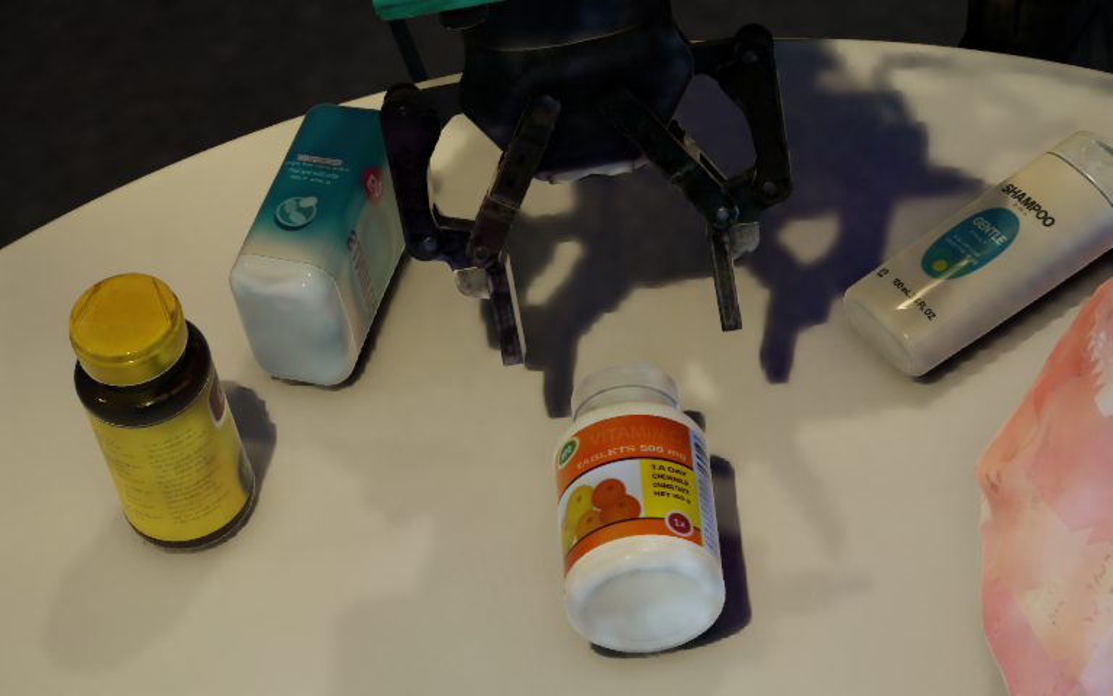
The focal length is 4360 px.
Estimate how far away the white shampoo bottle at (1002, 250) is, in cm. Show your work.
Real size: about 10.1 cm
Endpoints: (869, 342), (1096, 187)
Apparent size = sqrt((1096 - 869)^2 + (342 - 187)^2) = 275 px
Depth = focal length * real size / apparent size = 4360 * 10.1 / 275 = 160.1 cm
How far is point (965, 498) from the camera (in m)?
1.559
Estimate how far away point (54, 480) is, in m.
1.635
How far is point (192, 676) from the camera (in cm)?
156.5
